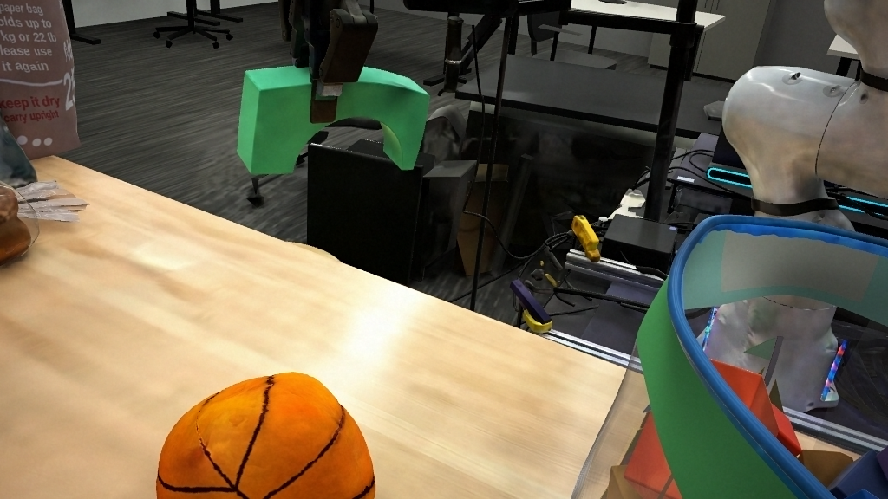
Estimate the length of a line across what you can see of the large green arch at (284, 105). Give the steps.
True size ≈ 8.2 cm
Edges: (284, 66), (284, 173)
Size in pixels = 173 - 66 = 107 px
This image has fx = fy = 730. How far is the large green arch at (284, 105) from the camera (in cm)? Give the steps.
Depth = focal length × true size / size in pixels = 730 × 8.2 / 107 = 55.9 cm
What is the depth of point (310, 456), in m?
0.45
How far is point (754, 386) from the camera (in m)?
0.32
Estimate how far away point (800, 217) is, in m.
0.80
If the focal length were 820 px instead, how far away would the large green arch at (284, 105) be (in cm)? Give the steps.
Depth = focal length × true size / size in pixels = 820 × 8.2 / 107 = 62.8 cm
